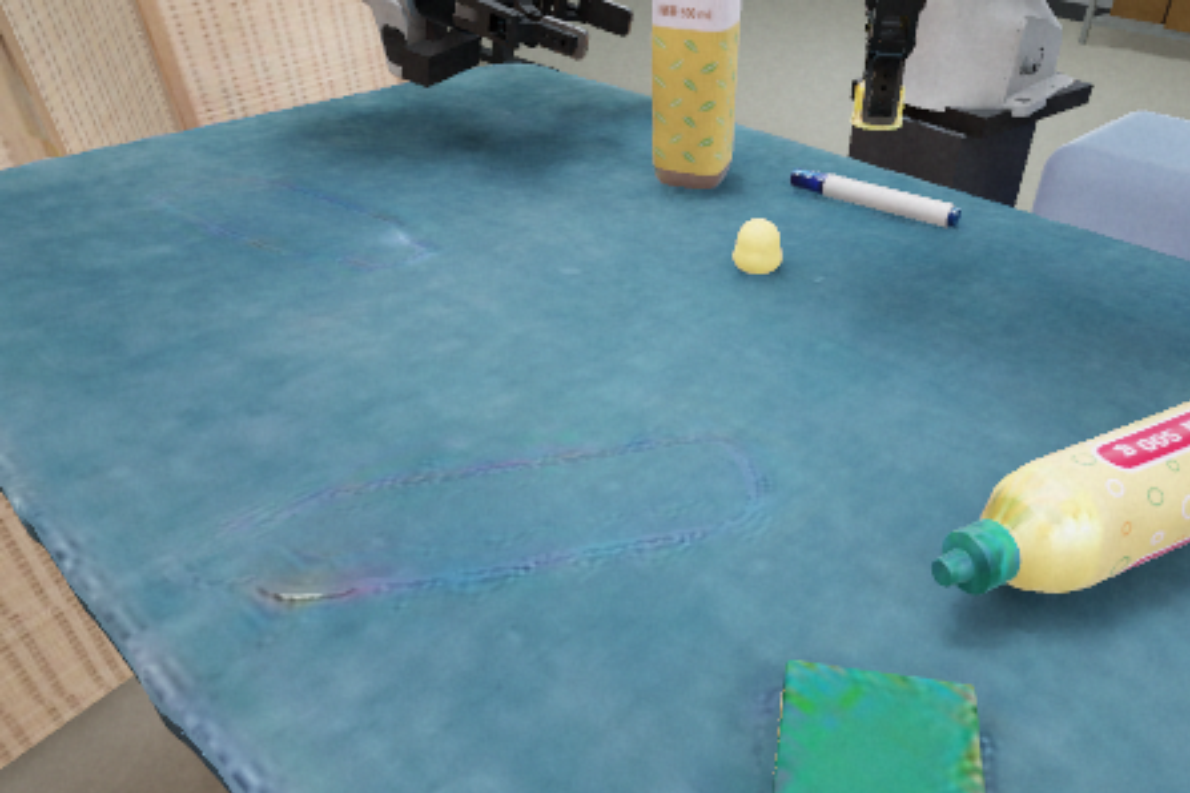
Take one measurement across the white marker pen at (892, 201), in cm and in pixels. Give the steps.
Real size ≈ 11.8 cm
Edges: (822, 183), (959, 218)
Apparent size = √((959 - 822)² + (218 - 183)²) = 141 px
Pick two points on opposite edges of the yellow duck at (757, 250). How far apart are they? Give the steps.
Real size ≈ 3.8 cm
Edges: (757, 218), (757, 274)
Apparent size = 274 - 218 = 56 px
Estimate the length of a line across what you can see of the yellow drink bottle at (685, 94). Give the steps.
Real size ≈ 6.6 cm
Edges: (652, 94), (734, 94)
Apparent size = 734 - 652 = 82 px
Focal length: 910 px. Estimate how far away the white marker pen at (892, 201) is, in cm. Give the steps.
Depth = focal length · real size / apparent size = 910 · 11.8 / 141 = 76.2 cm
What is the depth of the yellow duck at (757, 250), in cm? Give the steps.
Depth = focal length · real size / apparent size = 910 · 3.8 / 56 = 61.8 cm
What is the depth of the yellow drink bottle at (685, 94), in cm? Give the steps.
Depth = focal length · real size / apparent size = 910 · 6.6 / 82 = 73.2 cm
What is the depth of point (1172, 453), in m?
0.389
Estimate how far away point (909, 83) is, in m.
0.931
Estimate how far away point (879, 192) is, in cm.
73.7
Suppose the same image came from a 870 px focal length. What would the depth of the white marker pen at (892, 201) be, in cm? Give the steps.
Depth = focal length · real size / apparent size = 870 · 11.8 / 141 = 72.8 cm
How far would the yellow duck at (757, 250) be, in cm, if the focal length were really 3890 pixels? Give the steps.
Depth = focal length · real size / apparent size = 3890 · 3.8 / 56 = 264.0 cm
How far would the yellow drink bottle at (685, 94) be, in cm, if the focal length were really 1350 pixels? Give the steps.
Depth = focal length · real size / apparent size = 1350 · 6.6 / 82 = 108.7 cm
